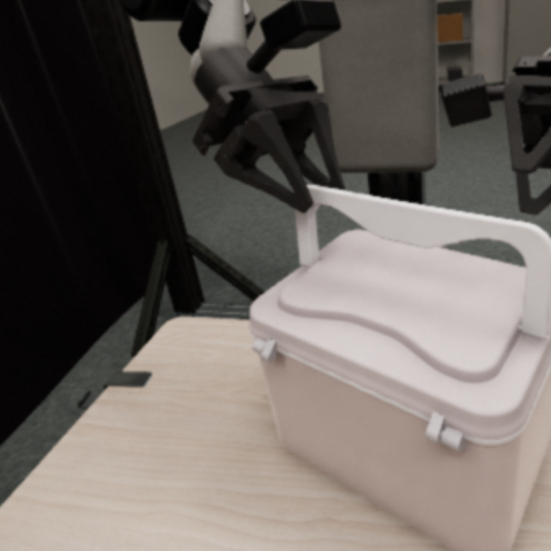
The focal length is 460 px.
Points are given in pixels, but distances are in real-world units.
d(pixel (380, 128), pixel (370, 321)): 0.421 m.
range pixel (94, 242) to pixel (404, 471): 1.637 m.
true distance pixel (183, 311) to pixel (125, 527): 1.377 m.
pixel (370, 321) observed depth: 0.323 m.
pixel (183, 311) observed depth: 1.775 m.
